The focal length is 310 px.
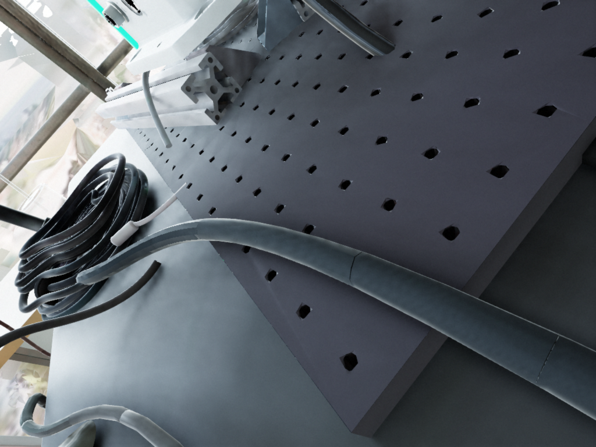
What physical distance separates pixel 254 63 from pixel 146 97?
0.10 m

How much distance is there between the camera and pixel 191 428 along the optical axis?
13.2 cm

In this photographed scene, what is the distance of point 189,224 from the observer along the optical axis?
0.17m

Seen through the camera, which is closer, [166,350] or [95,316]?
[166,350]

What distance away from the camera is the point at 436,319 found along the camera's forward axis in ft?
0.25

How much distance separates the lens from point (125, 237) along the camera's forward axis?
0.24 m

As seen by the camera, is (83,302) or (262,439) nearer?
(262,439)

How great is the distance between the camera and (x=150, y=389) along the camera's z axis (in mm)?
159

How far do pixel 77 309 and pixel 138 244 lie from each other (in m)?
0.11

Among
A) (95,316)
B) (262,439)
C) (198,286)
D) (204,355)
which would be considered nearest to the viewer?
(262,439)

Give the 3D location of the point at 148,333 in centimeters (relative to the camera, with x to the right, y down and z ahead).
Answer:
(-9.0, 6.6, 18.6)

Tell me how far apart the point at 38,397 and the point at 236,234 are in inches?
7.53

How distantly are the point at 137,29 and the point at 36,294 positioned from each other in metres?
0.23

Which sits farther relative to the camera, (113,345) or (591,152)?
(113,345)

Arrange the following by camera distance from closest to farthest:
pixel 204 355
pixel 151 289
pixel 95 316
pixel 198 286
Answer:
pixel 204 355
pixel 198 286
pixel 151 289
pixel 95 316

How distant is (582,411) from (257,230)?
4.24 inches

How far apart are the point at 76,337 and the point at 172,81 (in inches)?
8.54

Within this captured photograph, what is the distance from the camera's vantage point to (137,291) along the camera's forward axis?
0.22m

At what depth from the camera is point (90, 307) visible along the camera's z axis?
9.83 inches

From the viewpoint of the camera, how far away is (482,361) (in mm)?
87

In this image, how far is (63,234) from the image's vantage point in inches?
9.70

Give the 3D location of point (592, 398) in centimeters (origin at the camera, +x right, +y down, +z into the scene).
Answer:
(5.4, 3.2, 5.6)

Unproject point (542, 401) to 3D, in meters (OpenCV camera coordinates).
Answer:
(0.060, 0.044, 0.076)
